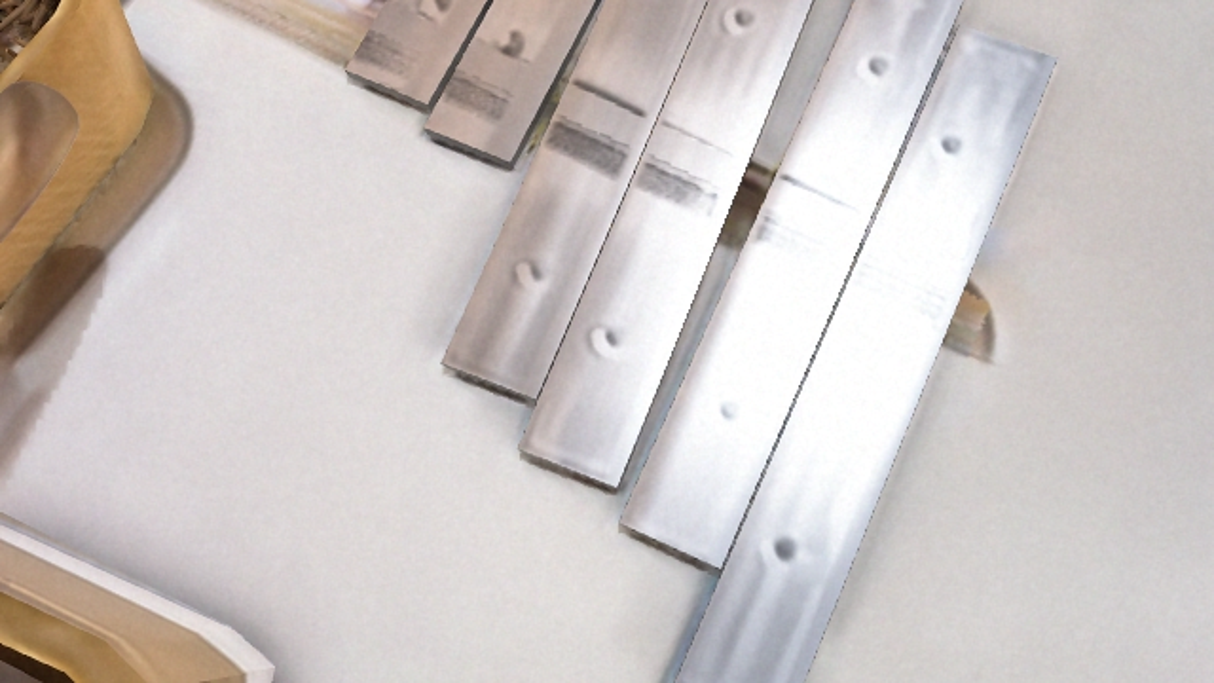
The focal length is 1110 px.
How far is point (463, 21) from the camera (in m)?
0.38
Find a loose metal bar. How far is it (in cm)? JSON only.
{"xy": [733, 105], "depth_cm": 36.1}
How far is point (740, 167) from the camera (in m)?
0.35
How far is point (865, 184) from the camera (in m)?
0.35
